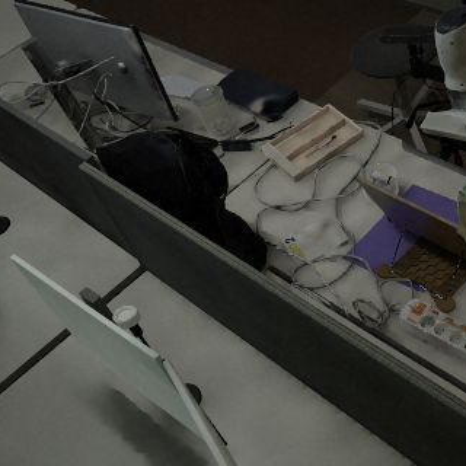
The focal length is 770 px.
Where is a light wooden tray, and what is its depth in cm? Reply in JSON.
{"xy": [286, 152], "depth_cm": 245.7}
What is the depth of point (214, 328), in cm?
204.0
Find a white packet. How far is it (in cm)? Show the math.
Pixel: (315, 235)
Edges: (291, 252), (341, 227)
Span in the image = √((341 − 291)² + (252 − 227)²) = 56 px
Physical span ≈ 15.8 cm
Distance from the camera = focal length × physical span ÷ span in the image = 770 × 15.8 ÷ 56 = 217.2 cm
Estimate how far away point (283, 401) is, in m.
1.840
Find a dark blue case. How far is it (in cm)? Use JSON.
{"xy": [261, 96], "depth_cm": 263.2}
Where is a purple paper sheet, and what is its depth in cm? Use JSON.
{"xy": [382, 242], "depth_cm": 212.4}
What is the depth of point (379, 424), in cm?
164.6
